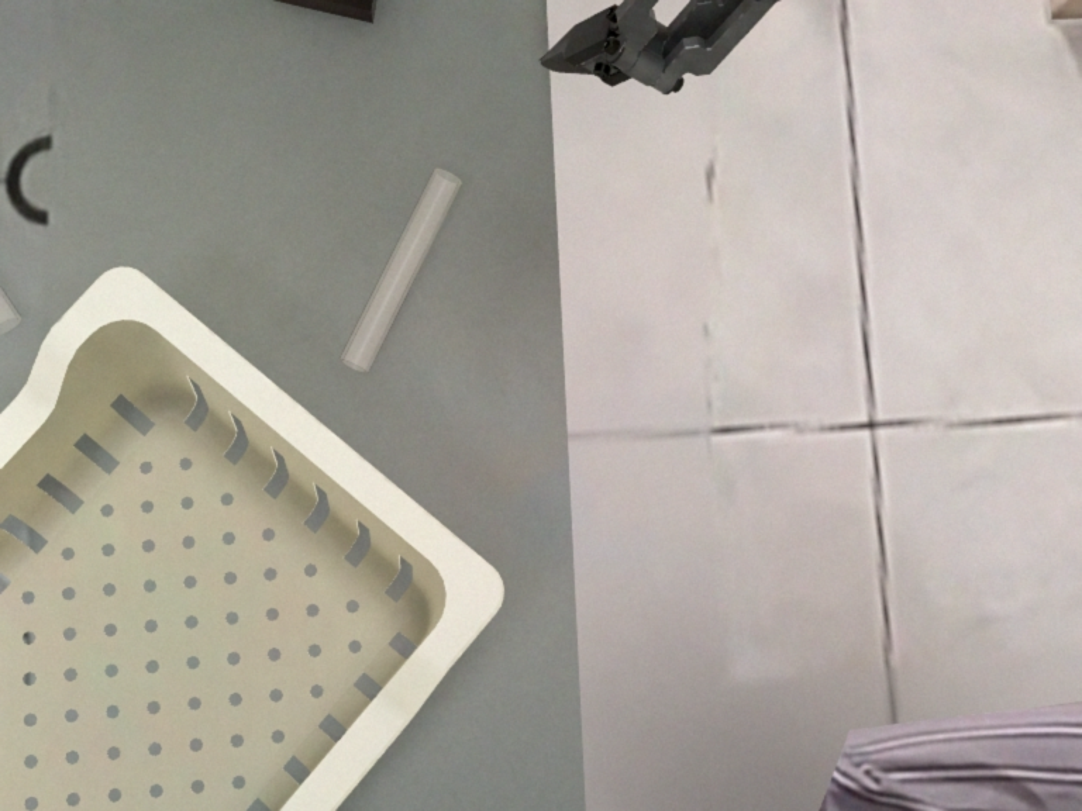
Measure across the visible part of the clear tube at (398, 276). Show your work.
True span ≈ 9.0 cm
Edge pixels: (352, 368), (450, 173)
Apparent span = √((450 − 352)² + (368 − 173)²) = 218 px
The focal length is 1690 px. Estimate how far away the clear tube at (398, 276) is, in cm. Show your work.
Distance = focal length × true span / apparent span = 1690 × 9.0 / 218 = 69.8 cm
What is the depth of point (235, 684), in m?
0.651
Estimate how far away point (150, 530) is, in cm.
66.3
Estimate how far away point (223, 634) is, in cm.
65.5
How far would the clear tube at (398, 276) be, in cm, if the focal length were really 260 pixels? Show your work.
Distance = focal length × true span / apparent span = 260 × 9.0 / 218 = 10.7 cm
